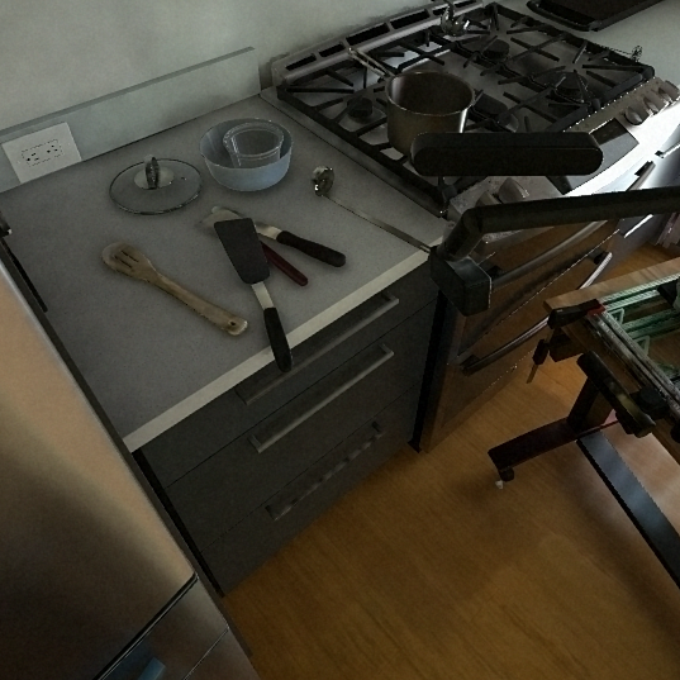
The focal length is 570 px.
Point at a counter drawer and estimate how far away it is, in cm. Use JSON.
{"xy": [399, 350], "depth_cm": 126.6}
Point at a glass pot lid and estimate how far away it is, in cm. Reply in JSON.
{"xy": [180, 186], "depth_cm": 108.8}
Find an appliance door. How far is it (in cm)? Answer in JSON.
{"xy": [521, 336], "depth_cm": 148.8}
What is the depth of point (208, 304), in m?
0.916
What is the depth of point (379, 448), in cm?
156.4
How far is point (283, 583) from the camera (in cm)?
150.8
